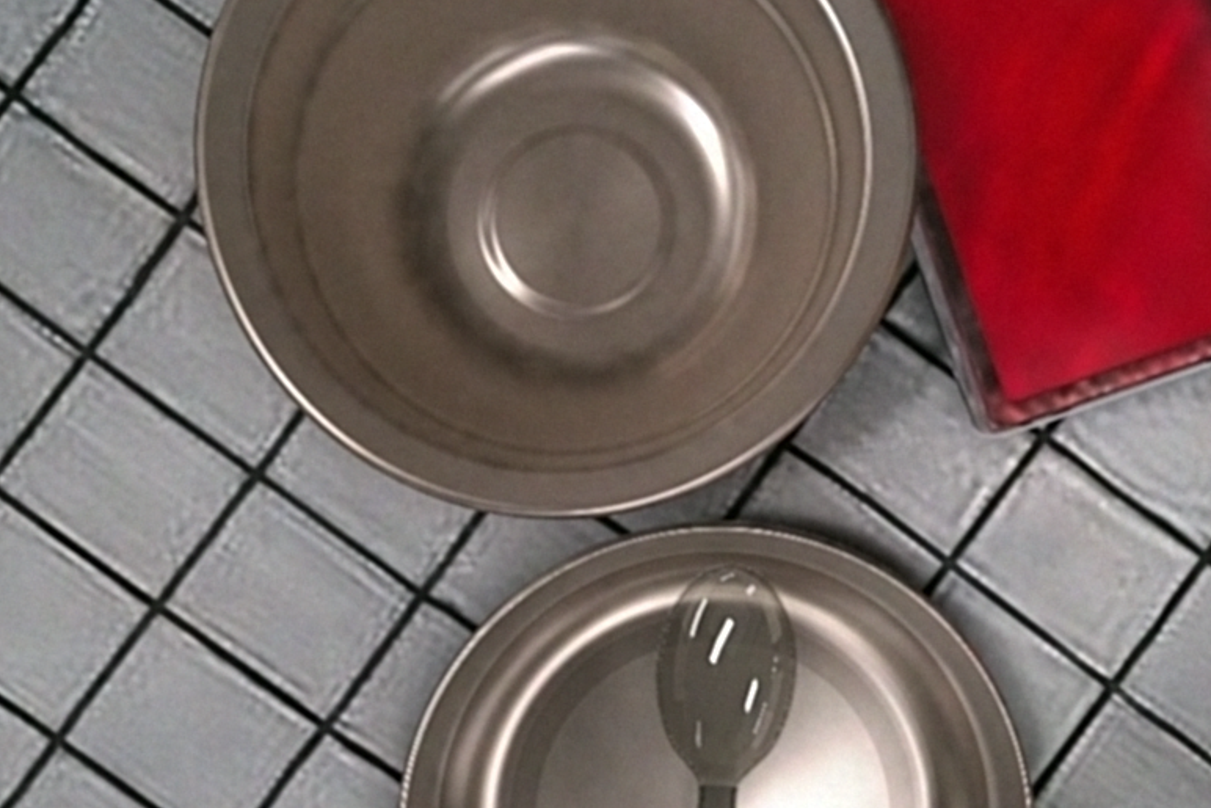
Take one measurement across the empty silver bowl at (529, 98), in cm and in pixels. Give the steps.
Physical size ≈ 13.5 cm
Opposite edges: (194, 160), (920, 160)
Size in the image = 920 - 194 = 726 px
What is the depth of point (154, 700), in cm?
22.4
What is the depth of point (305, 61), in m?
0.190
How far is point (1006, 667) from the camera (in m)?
0.227
